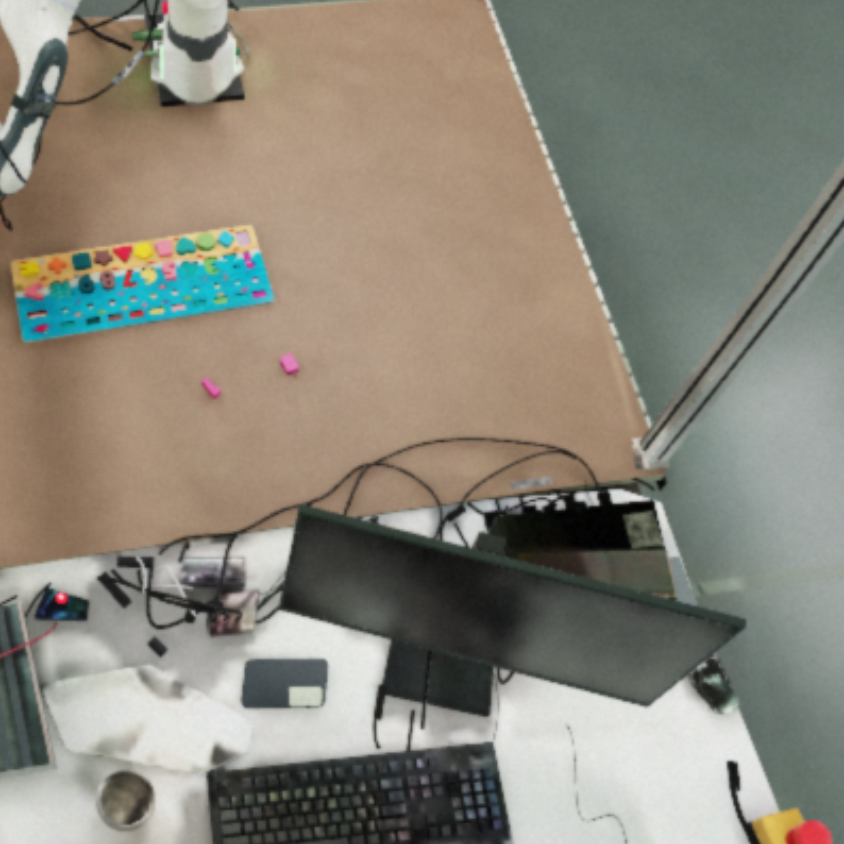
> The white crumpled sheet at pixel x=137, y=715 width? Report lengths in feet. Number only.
0.5
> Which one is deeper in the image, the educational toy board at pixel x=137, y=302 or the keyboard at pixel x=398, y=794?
educational toy board
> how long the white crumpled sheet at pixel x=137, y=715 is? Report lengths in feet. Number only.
1.0
